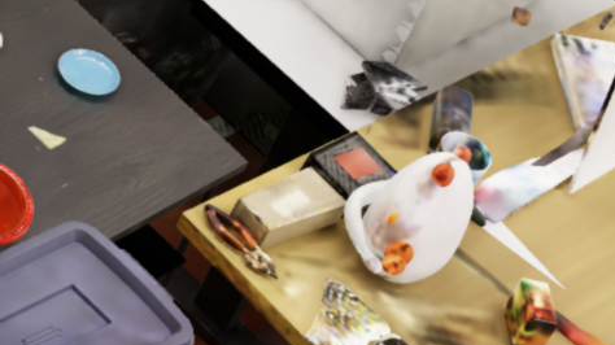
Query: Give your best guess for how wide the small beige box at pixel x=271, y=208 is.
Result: 0.3ft
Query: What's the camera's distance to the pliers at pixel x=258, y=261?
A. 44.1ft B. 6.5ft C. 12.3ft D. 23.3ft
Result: C.
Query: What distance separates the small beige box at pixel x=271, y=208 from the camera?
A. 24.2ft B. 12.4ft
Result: B.
